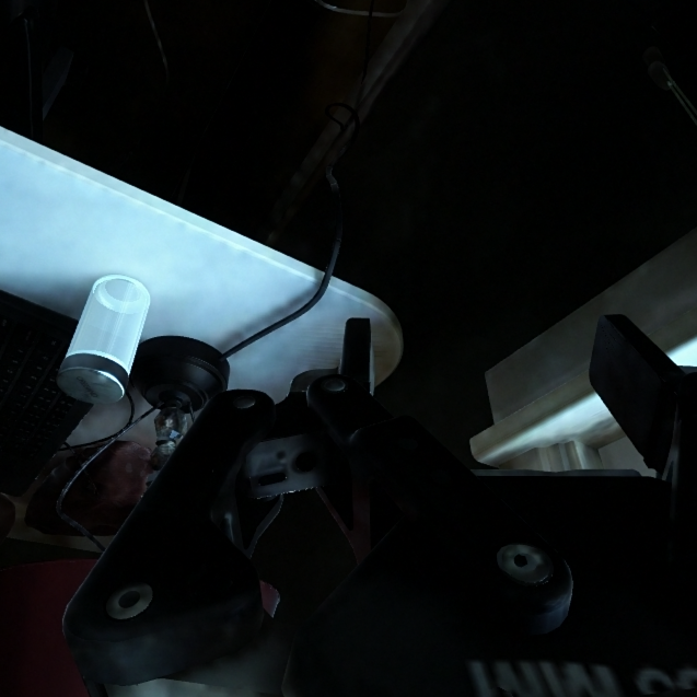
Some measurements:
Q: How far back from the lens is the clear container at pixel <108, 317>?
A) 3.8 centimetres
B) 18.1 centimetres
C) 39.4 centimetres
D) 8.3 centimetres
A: C
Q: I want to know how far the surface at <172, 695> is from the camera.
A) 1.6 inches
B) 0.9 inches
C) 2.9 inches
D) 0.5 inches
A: C
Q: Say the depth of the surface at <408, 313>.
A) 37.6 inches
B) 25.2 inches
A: B
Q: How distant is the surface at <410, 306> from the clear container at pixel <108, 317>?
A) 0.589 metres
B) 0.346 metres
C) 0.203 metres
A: B
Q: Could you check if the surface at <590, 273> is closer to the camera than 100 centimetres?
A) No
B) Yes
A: B
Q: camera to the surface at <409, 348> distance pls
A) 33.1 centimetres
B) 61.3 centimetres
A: B
